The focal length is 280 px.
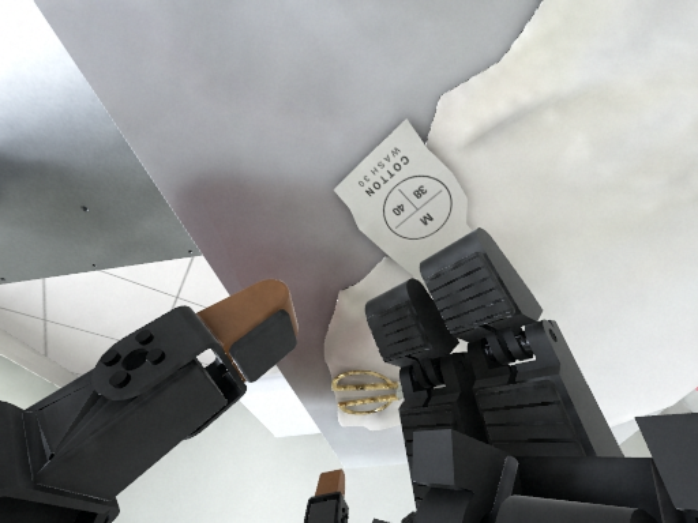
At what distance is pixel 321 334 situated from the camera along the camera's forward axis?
0.318 metres

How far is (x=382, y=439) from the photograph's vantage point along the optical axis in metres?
0.535

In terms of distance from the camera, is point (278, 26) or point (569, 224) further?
point (569, 224)

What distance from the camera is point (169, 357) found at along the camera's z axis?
0.073 m

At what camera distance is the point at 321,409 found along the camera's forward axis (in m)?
0.443

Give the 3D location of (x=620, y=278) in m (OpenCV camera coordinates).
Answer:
(0.263, 0.016, 0.267)

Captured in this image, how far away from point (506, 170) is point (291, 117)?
0.498 feet

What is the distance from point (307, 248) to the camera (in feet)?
0.786

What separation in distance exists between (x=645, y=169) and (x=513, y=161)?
9.5cm

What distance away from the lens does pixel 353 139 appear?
18.3 cm

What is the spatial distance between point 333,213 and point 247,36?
0.381ft

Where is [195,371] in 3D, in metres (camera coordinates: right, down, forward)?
(-0.042, 0.030, 0.076)

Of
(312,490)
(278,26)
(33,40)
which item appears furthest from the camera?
(312,490)

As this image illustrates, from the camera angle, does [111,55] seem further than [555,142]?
No

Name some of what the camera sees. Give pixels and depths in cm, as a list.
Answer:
- gold handled scissors [351, 387]: 37.7 cm

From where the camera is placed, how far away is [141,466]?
0.255 feet

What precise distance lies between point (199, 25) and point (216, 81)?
0.97 inches

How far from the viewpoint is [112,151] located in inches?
19.15
